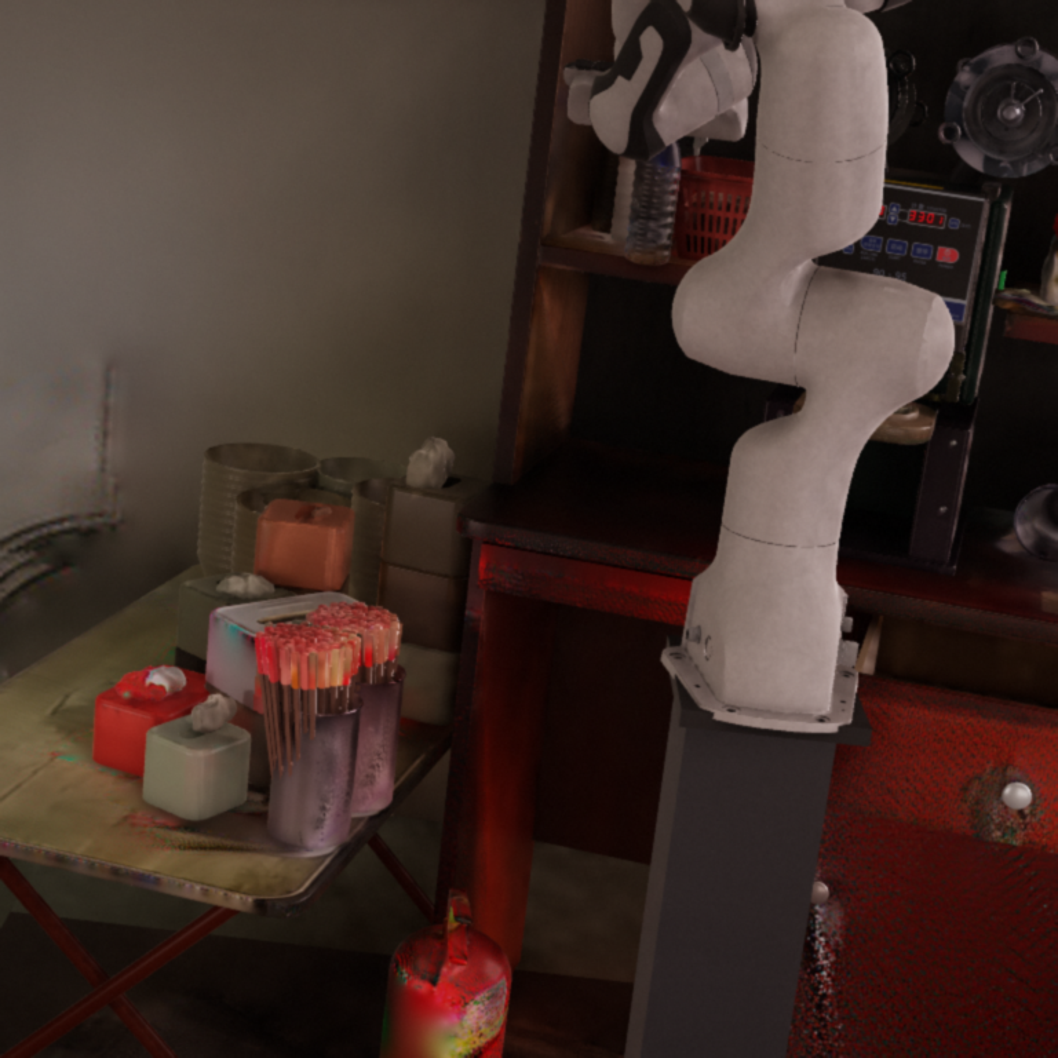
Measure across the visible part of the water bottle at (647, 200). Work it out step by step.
Actual span ≈ 5.2 cm
Opposite edges: (632, 199), (676, 204)
Span in pixels = √((676 - 632)² + (204 - 199)²) = 44 px
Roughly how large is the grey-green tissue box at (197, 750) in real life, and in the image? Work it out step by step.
Actual span ≈ 13.3 cm
Opposite edges: (193, 820), (200, 702)
Span in pixels = √((200 - 193)² + (820 - 702)²) = 118 px
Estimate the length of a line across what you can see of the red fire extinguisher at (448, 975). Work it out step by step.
Actual span ≈ 13.9 cm
Opposite edges: (388, 969), (510, 982)
Span in pixels = √((510 - 388)² + (982 - 969)²) = 123 px
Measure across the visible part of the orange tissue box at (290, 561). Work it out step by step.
Actual span ≈ 12.5 cm
Opposite edges: (255, 563), (351, 559)
Span in pixels = √((351 - 255)² + (563 - 559)²) = 96 px
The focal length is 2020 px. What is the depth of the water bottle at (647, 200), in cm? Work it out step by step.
Distance = focal length × actual span / span in pixels = 2020 × 5.2 / 44 = 238.7 cm
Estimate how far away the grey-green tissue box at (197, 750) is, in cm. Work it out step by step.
Distance = focal length × actual span / span in pixels = 2020 × 13.3 / 118 = 227.7 cm
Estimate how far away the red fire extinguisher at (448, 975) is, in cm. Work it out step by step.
Distance = focal length × actual span / span in pixels = 2020 × 13.9 / 123 = 228.3 cm
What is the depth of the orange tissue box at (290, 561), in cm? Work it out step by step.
Distance = focal length × actual span / span in pixels = 2020 × 12.5 / 96 = 263.0 cm
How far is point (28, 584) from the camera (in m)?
3.345
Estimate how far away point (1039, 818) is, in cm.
203.7
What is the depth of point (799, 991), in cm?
239.7
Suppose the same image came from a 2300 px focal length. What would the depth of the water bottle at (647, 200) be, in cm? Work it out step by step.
Distance = focal length × actual span / span in pixels = 2300 × 5.2 / 44 = 271.8 cm
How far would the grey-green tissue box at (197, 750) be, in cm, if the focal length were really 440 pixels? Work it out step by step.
Distance = focal length × actual span / span in pixels = 440 × 13.3 / 118 = 49.6 cm
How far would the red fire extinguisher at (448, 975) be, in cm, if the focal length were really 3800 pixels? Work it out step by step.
Distance = focal length × actual span / span in pixels = 3800 × 13.9 / 123 = 429.4 cm
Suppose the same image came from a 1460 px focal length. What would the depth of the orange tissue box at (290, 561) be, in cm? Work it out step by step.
Distance = focal length × actual span / span in pixels = 1460 × 12.5 / 96 = 190.1 cm
